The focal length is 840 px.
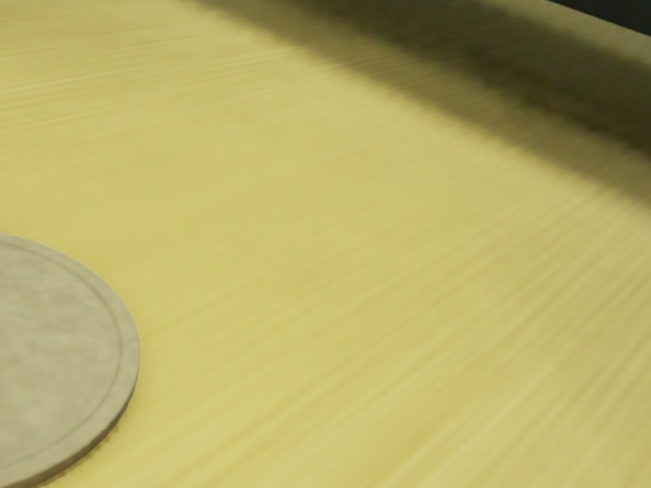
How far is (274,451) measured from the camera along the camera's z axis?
0.181 m

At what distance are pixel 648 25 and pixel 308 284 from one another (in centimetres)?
59.4

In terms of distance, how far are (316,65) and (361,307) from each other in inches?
8.05

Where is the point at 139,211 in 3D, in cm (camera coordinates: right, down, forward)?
(-5.6, -1.0, 25.2)

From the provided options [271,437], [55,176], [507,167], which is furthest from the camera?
[507,167]

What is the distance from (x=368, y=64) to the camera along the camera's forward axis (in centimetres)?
43.3

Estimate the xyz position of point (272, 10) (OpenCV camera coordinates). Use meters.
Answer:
(-0.031, -0.134, 0.479)

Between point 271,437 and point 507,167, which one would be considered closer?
point 271,437

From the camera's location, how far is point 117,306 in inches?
7.95

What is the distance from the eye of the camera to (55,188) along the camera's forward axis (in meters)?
0.251

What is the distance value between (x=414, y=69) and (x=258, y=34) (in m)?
0.084

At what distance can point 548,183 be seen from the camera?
0.349 metres

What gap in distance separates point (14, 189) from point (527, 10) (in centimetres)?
49.0

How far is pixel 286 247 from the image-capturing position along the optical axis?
255mm

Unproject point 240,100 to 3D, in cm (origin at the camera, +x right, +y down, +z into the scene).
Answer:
(-3.6, -6.0, 34.9)

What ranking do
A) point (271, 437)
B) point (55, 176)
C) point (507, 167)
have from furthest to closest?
point (507, 167) > point (55, 176) > point (271, 437)

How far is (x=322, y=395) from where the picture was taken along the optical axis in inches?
7.90

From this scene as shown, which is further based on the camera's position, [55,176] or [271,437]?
[55,176]

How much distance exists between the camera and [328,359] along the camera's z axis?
0.213 m

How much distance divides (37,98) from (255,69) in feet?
0.374

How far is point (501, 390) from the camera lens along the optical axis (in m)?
0.220

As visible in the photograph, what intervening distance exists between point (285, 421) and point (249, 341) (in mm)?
28
